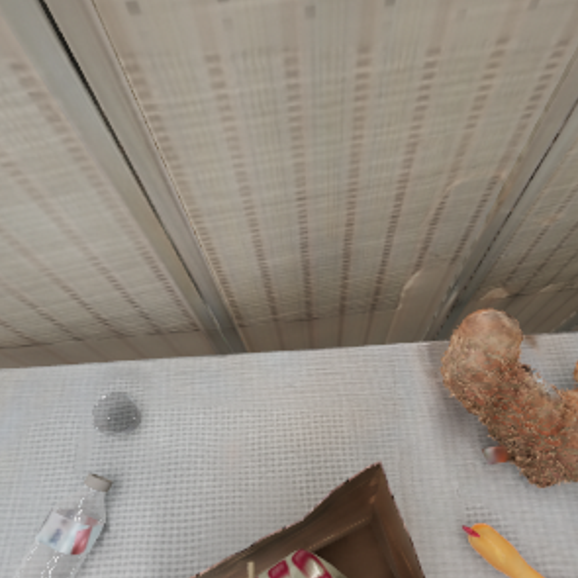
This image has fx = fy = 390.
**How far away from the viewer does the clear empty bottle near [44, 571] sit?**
37.3 cm.

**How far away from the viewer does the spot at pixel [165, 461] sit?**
47.5 cm.

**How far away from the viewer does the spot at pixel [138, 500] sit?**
45.1 cm.

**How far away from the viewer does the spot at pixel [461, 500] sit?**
41.6 cm.

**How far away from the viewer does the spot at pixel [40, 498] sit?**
46.2 cm.

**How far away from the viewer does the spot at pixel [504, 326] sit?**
35.6 cm.

